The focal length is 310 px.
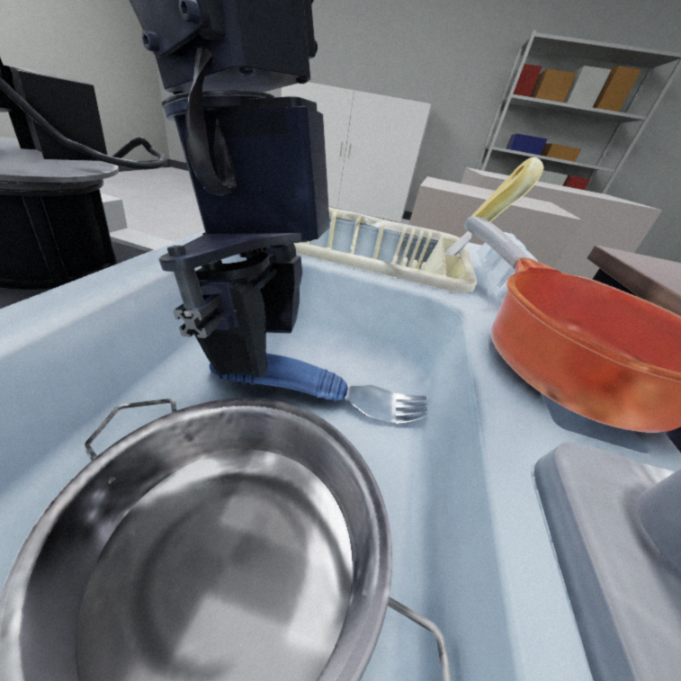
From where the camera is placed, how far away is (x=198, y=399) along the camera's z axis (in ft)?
0.559

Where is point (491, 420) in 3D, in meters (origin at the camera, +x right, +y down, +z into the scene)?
(0.056, 0.030, 0.114)

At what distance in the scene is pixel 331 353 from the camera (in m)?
0.221

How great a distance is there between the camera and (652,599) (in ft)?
0.210

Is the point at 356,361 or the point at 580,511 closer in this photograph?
the point at 580,511

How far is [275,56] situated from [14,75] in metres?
0.231

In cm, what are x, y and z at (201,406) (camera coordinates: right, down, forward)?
(-5.5, 2.6, 12.1)

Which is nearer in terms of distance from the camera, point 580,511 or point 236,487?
point 580,511

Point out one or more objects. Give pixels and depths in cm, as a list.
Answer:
- blue handled fork [377,401]: 18.5 cm
- yellow dish rack [457,269]: 24.9 cm
- knife [506,193]: 21.2 cm

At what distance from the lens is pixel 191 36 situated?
0.267 feet

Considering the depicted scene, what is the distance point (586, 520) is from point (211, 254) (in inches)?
5.05

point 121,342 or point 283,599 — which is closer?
point 283,599

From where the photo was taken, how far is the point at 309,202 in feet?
0.368

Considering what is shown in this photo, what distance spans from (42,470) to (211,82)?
16.0 centimetres

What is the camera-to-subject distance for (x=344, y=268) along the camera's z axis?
21.2 cm

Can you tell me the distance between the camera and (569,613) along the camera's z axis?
6.8 cm

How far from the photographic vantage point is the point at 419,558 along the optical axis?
0.118 meters

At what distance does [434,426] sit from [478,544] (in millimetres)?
75
